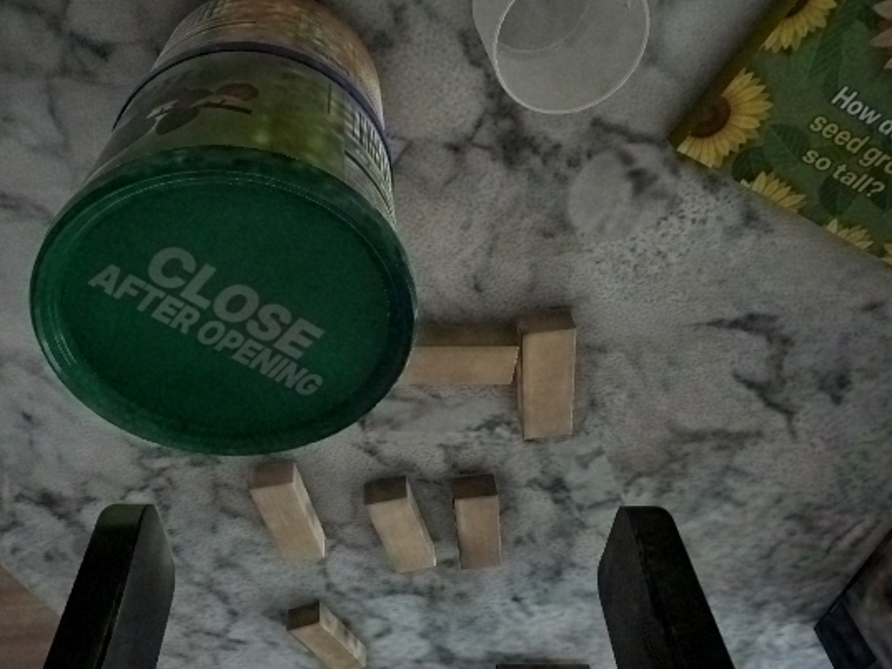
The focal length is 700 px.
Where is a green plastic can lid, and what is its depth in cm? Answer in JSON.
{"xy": [173, 313], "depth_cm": 16.0}
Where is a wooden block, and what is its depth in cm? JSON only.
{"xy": [468, 498], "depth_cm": 39.7}
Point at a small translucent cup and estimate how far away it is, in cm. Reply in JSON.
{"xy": [531, 55], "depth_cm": 25.9}
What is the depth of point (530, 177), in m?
0.29
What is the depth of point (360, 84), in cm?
21.6
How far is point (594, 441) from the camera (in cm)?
39.5
